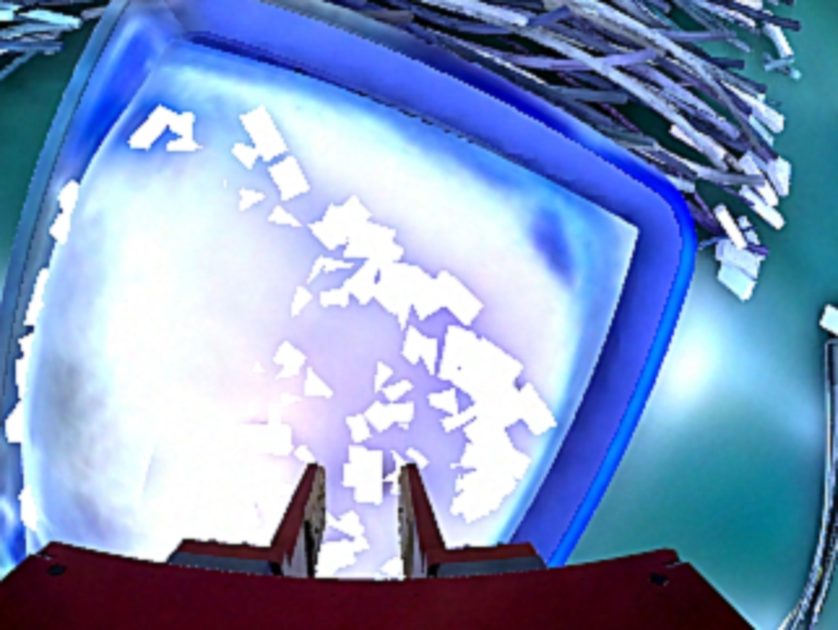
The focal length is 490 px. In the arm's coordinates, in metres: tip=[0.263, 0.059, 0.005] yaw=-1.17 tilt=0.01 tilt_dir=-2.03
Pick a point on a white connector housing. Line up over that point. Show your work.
White connector housing: pixel (251, 433)
Going straight down, the gripper lands at: (362, 482)
Error right in the picture ≈ -0.042 m
Error up in the picture ≈ 0.020 m
Picture right, in the arm's axes = (cos(yaw), sin(yaw)) = (cos(-1.17), sin(-1.17)) = (0.390, -0.921)
Picture up, in the arm's axes = (-sin(yaw), cos(yaw)) = (0.921, 0.390)
Move = error right × picture right + error up × picture up = -0.042 × (0.390, -0.921) + 0.020 × (0.921, 0.390) = (0.002, 0.046) m
Goal = tip + move = (0.263, 0.059) + (0.002, 0.046) = (0.265, 0.105) m
Length of the move = √(0.002² + 0.046²) = 0.046 m
Already lined up (within 0.02 m)? 0.046 ≥ 0.02, so no
